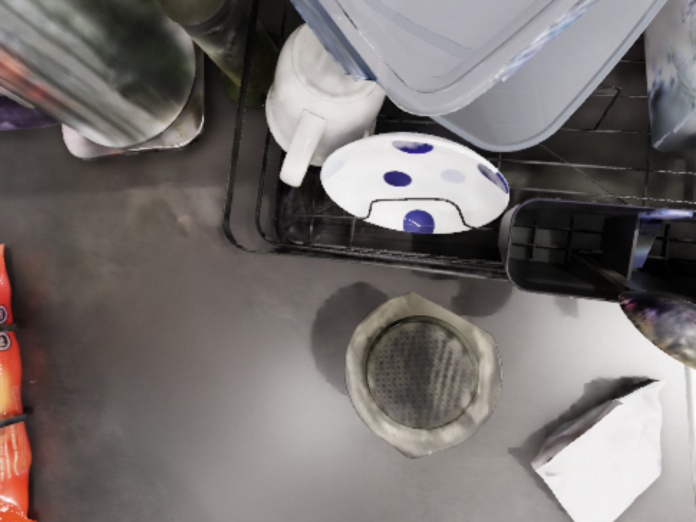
### I need to know: is the silver utensil at column 688, row 337 over 16 cm from the camera?
A) Yes
B) No
A

### What distance is the white tissue at column 606, row 458 from the camera at?
A) 13.7 cm
B) 38.4 cm
C) 22.9 cm
D) 64.3 cm
B

### distance camera the surface at column 98, row 89
A) 62.0 cm
B) 40.5 cm
B

### distance from camera to the surface at column 313, row 466?
A) 45.1 cm
B) 81.7 cm
C) 13.8 cm
D) 24.9 cm
A

### how about the surface at column 692, row 390, is it farther than 21 cm from the camera
A) No
B) Yes
B

